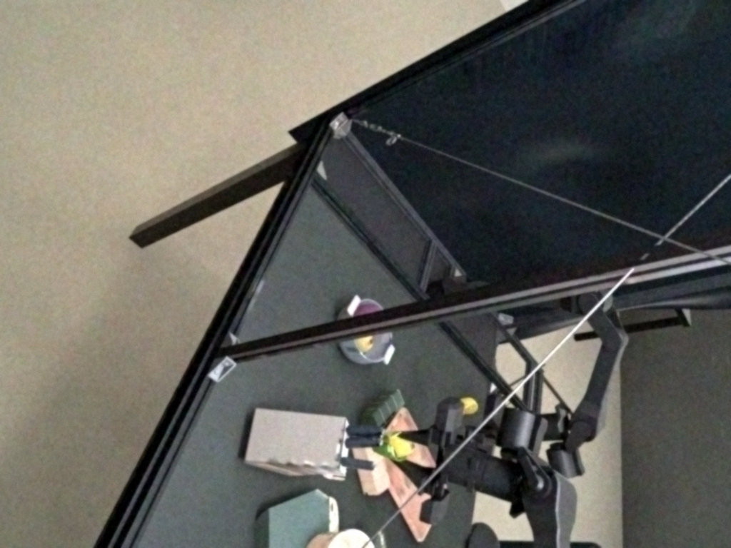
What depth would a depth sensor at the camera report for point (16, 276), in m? 1.39
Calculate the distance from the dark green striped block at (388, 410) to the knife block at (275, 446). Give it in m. 0.31
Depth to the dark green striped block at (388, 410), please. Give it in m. 1.09
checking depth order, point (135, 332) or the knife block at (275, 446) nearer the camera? knife block at (275, 446)
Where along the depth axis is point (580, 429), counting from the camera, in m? 1.14
